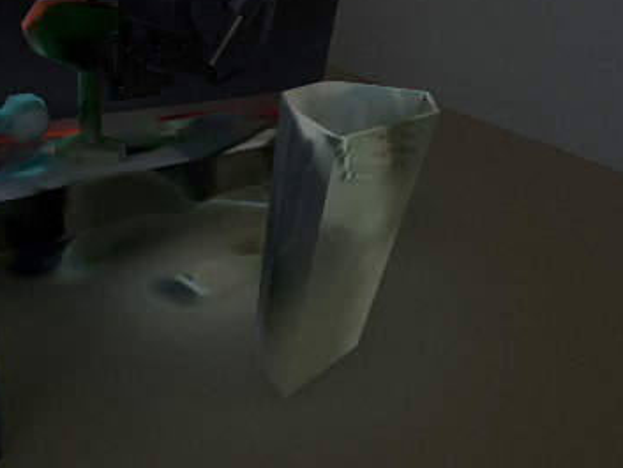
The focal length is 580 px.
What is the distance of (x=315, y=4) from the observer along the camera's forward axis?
1.325 meters

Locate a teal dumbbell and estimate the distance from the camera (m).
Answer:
[32, 112], 0.842 m

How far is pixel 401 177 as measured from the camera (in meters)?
0.583

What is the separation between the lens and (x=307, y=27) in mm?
1342

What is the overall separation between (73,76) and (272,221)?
0.593m

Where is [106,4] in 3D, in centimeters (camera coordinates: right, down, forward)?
(-23.7, -26.6, 64.7)

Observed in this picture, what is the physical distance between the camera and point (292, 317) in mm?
570

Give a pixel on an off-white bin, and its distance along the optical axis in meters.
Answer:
(311, 292), 0.547 meters

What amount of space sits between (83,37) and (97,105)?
11.4cm

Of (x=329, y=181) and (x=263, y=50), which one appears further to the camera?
(x=263, y=50)

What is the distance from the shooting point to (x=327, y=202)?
487mm

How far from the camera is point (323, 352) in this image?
646 millimetres

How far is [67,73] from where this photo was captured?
3.142 feet

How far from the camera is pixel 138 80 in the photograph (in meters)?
0.605

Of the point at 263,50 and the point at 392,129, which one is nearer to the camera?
the point at 392,129

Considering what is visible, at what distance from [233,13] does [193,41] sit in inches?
2.45

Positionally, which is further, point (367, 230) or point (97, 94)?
point (97, 94)

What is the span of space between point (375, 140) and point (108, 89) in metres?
0.307

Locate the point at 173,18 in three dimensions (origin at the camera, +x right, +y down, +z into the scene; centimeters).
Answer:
(-11.3, -17.7, 46.4)
